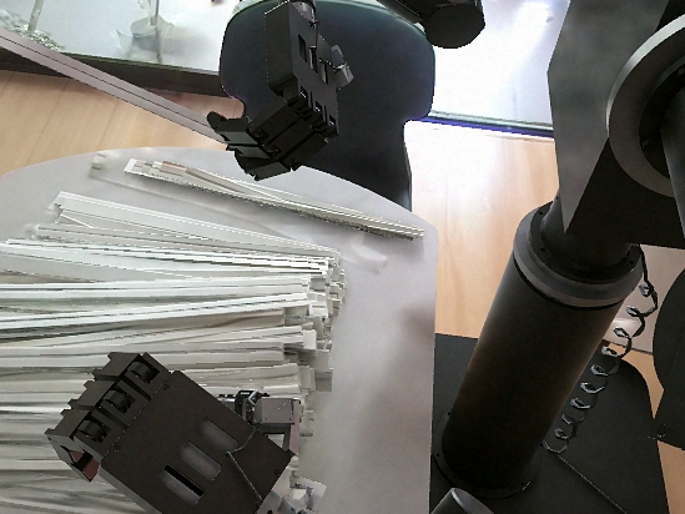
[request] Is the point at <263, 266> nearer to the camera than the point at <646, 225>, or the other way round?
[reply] The point at <646, 225> is nearer.
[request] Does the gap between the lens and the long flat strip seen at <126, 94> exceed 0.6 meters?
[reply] yes
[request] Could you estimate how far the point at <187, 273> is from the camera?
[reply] Roughly 1.26 meters.
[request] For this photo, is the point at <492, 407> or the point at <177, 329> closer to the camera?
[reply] the point at <177, 329>
